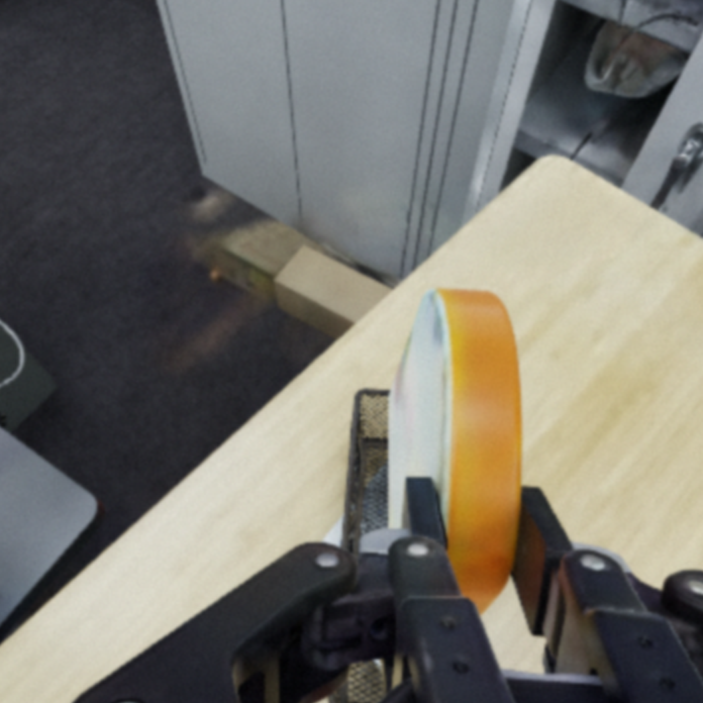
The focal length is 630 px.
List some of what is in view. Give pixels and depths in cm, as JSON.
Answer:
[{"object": "black mesh organizer", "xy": [367, 444], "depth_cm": 36.2}]

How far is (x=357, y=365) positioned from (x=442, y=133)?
87.5 centimetres

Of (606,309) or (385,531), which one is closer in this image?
(385,531)

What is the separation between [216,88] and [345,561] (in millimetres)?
1547

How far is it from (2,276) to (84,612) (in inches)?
60.65

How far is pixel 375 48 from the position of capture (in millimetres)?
1142

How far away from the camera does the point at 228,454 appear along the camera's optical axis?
1.239 feet

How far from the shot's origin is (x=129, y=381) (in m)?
1.48

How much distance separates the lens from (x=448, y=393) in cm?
15.9

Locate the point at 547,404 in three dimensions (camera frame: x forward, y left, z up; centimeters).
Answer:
(39.5, -12.4, -3.5)

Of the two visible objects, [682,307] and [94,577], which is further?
[682,307]

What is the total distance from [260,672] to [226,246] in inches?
65.14

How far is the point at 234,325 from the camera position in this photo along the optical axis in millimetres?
1560

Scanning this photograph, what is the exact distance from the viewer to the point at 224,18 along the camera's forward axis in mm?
1324

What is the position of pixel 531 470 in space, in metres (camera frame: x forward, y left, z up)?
(0.371, -0.109, -0.073)

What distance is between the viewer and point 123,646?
31.8 centimetres

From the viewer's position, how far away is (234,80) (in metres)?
1.44

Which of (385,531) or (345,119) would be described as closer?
(385,531)
